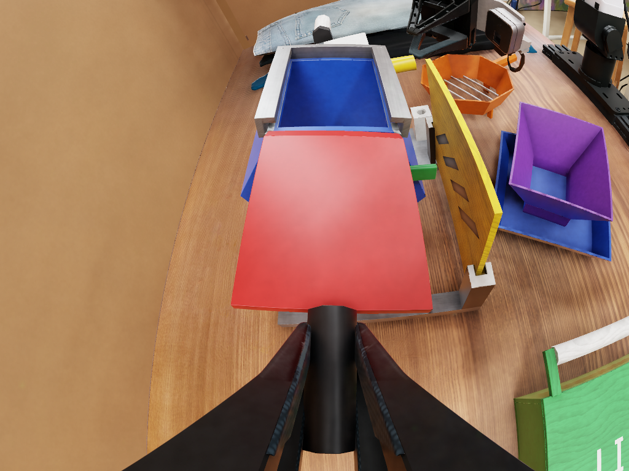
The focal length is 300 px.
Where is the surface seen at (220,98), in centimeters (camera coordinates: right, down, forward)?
(-23.3, -33.9, 65.1)

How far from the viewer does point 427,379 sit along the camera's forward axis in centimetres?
23.8

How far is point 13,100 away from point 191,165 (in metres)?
0.35

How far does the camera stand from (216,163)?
0.51m

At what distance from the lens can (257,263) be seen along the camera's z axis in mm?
105

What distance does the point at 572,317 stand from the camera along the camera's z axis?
8.18 inches

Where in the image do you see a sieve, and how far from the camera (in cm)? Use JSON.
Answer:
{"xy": [465, 70], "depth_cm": 38.9}

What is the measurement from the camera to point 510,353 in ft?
0.72

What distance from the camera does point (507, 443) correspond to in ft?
0.58

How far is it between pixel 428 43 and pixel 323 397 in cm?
63.3

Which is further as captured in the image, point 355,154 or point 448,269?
point 448,269

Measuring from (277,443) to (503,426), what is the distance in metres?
0.27

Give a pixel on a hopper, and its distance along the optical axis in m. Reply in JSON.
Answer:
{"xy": [538, 141], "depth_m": 0.273}

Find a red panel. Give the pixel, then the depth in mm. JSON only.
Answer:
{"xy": [341, 259], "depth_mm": 105}

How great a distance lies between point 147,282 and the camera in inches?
14.60

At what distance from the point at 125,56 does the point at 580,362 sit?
0.72 m

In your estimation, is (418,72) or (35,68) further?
(418,72)

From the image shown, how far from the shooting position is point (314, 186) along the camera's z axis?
4.83 inches

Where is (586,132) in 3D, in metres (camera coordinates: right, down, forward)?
(0.316, -0.120, 0.225)

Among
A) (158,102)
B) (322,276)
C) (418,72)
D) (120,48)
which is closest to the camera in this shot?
(322,276)

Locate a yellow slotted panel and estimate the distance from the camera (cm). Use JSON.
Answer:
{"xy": [454, 154], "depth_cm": 21.8}
